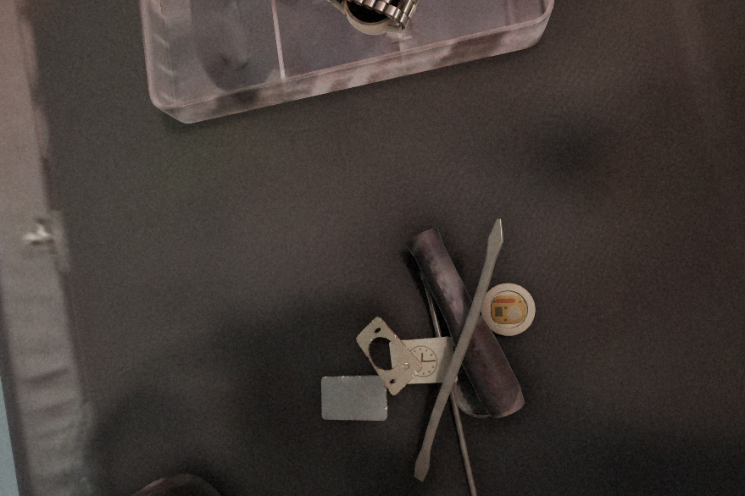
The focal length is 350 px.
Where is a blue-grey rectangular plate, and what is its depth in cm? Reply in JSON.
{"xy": [341, 393], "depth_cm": 15.7}
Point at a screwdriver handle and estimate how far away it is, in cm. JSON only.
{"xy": [484, 376], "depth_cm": 13.2}
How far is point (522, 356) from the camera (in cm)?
14.9
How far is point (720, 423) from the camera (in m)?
0.138
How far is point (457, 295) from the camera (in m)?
0.137
